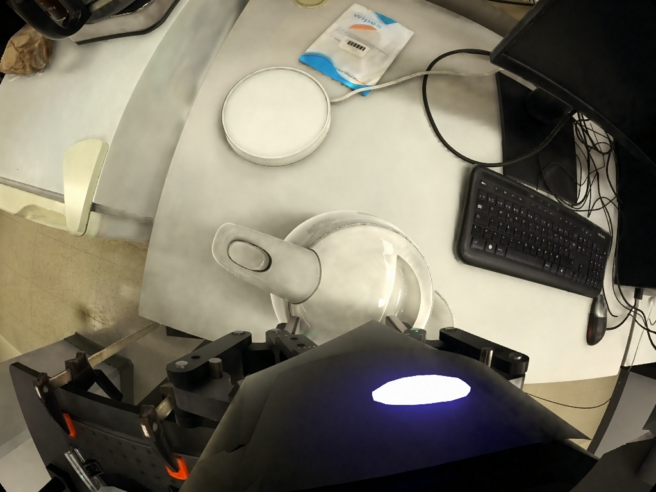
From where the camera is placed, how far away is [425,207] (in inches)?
15.92

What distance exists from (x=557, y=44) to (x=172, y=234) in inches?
21.33

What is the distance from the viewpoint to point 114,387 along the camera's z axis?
1.219 ft

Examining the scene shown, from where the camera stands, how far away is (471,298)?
16.06 inches

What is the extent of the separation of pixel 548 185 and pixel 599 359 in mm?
518

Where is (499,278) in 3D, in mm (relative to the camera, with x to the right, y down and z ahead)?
(294, 55, 414)

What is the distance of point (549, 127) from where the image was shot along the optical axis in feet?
1.399

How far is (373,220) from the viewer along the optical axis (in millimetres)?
203

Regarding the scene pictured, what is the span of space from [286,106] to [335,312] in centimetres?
31.9

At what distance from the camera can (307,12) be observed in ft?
1.306

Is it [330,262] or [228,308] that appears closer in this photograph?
[330,262]

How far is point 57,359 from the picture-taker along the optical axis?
72.1 cm

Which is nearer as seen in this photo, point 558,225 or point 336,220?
point 336,220

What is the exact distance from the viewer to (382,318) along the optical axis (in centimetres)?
19.0

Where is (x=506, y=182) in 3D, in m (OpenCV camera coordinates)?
(0.297, -0.105, 0.391)

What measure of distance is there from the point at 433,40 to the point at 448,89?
12.5cm

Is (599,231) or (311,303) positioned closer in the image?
(311,303)
